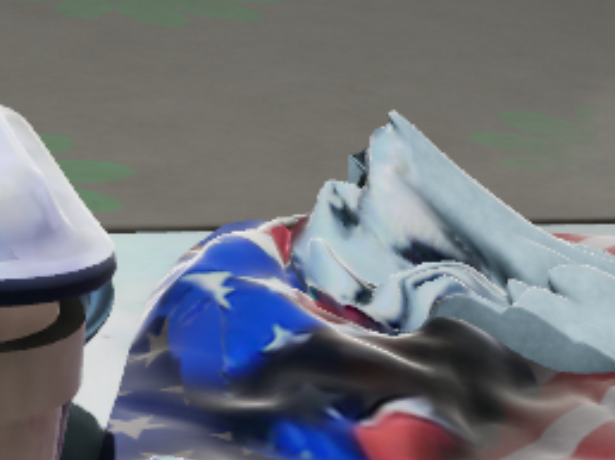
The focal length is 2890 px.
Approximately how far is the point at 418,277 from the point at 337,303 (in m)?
0.042

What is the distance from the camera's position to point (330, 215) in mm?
1446

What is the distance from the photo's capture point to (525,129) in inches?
71.78

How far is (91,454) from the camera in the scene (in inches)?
49.93

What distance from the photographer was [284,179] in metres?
1.677

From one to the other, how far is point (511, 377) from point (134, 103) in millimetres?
496

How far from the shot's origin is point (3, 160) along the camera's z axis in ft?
2.414

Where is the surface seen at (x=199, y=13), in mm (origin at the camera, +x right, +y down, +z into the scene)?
(-77, -154, 2049)

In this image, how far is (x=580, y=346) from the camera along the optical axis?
1.391m

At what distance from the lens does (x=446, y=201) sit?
144.0 cm

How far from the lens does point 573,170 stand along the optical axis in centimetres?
174.5

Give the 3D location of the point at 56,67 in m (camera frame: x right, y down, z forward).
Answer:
(-0.164, -0.105, 1.874)
